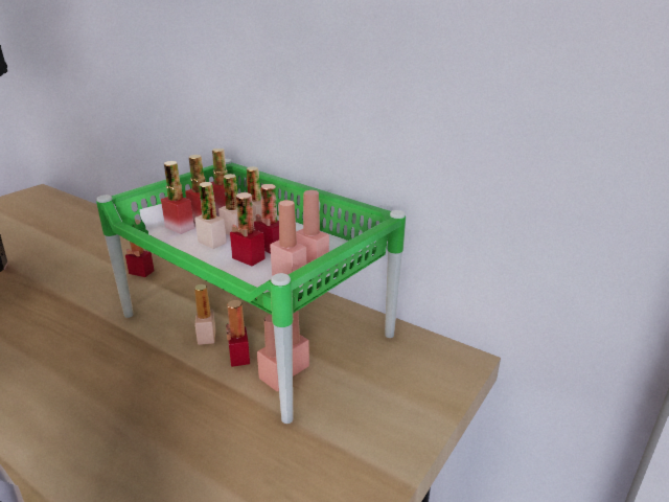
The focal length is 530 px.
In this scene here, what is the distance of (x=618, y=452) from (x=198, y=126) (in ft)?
2.246

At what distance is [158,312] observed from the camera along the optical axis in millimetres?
703

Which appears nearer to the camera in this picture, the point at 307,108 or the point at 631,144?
the point at 631,144

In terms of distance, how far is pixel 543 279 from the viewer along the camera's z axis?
0.557 meters

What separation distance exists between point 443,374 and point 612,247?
22.2 cm

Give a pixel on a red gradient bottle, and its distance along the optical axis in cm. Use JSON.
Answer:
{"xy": [176, 212], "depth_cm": 62.5}

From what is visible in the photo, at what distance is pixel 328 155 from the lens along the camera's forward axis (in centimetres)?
65.8

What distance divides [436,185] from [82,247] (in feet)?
1.977

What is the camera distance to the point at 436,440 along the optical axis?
511 mm

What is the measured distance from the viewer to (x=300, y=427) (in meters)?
0.526

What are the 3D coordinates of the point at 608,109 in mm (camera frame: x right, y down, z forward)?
(240, -124, 462)

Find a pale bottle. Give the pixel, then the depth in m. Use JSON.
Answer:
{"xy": [211, 234], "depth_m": 0.595}

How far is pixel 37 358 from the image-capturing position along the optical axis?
0.617m

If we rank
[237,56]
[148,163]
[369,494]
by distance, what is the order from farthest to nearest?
[148,163]
[237,56]
[369,494]

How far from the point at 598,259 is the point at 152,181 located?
0.697 m

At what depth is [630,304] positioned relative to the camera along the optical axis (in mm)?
514

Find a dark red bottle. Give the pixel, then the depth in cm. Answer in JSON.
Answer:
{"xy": [254, 245], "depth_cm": 56.1}

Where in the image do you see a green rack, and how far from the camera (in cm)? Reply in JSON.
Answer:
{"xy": [282, 319], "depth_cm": 46.5}

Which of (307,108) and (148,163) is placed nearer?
(307,108)

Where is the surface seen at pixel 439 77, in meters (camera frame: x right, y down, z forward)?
(0.107, -0.177, 0.539)

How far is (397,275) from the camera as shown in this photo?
24.07 inches
